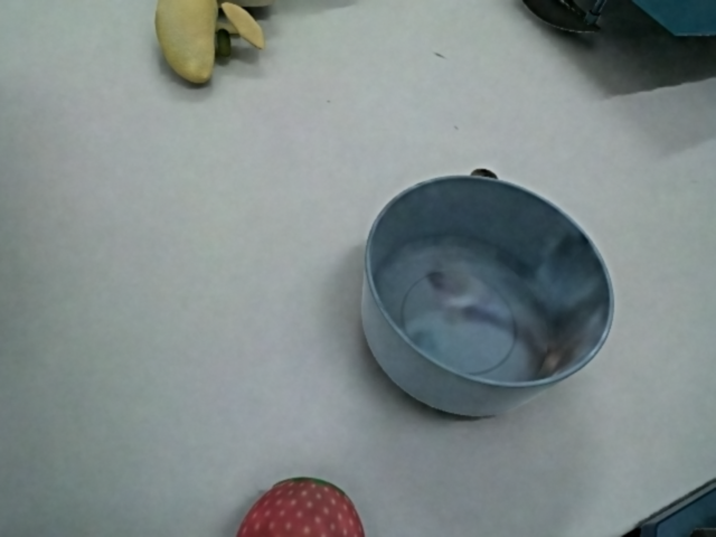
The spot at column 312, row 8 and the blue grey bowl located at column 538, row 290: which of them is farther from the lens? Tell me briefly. Probably the spot at column 312, row 8.
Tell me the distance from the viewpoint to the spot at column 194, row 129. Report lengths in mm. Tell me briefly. Estimated at 330mm.
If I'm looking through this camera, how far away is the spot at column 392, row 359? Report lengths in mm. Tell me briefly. Close to 221mm.
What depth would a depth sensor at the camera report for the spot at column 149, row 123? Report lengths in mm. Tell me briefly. Roughly 329mm.
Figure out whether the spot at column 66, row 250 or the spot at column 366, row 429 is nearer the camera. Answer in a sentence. That would be the spot at column 366, row 429.
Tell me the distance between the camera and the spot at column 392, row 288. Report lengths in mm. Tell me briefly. Maybe 272mm.
